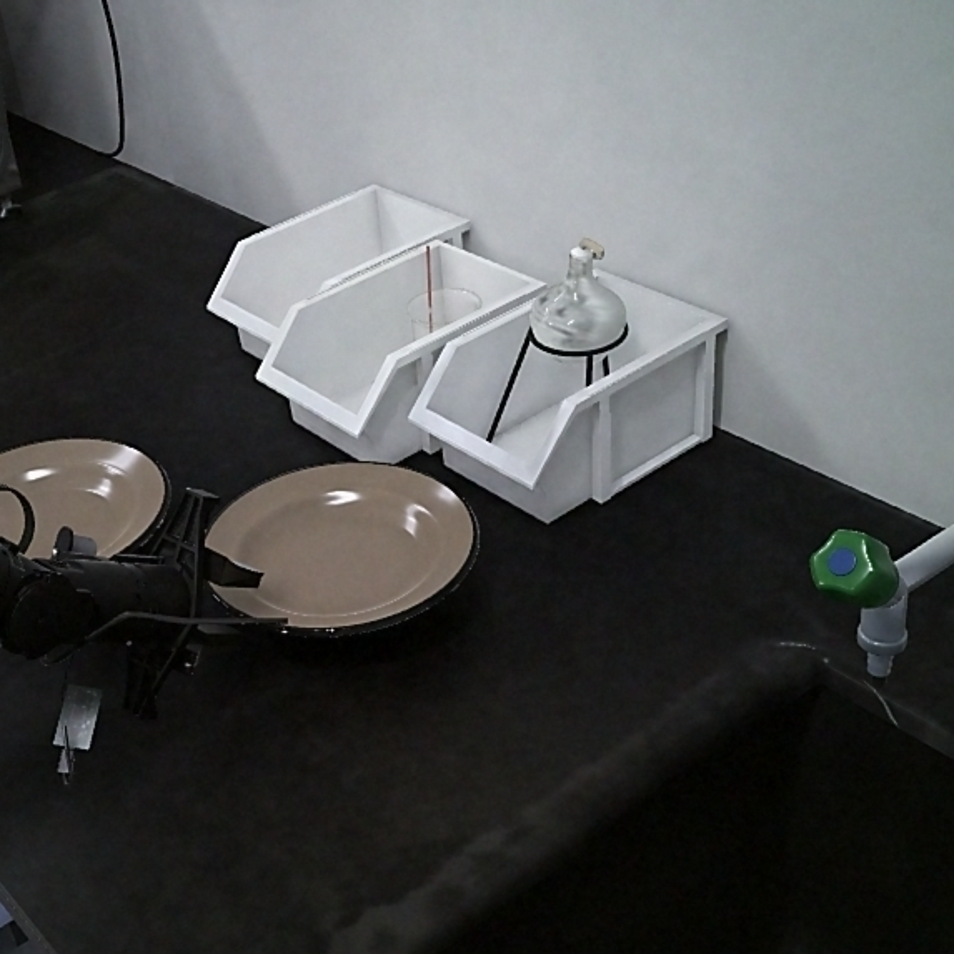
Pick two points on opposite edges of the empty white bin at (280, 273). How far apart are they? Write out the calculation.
True size ≈ 25.2 cm
Edges: (221, 316), (425, 203)
Apparent size = √((425 - 221)² + (316 - 203)²) = 233 px
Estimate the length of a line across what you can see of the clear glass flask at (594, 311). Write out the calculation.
True size ≈ 6.9 cm
Edges: (557, 284), (622, 332)
Apparent size = √((622 - 557)² + (332 - 284)²) = 81 px
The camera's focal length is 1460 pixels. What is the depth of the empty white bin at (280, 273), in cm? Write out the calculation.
Depth = focal length × true size / apparent size = 1460 × 25.2 / 233 = 157.9 cm
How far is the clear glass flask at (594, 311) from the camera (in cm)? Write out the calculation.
Depth = focal length × true size / apparent size = 1460 × 6.9 / 81 = 124.4 cm
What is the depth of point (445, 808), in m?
1.010
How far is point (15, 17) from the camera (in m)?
2.183
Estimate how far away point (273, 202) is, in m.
1.814
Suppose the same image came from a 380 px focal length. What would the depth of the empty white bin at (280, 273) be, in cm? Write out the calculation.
Depth = focal length × true size / apparent size = 380 × 25.2 / 233 = 41.1 cm
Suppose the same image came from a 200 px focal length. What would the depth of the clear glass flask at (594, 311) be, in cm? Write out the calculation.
Depth = focal length × true size / apparent size = 200 × 6.9 / 81 = 17.0 cm
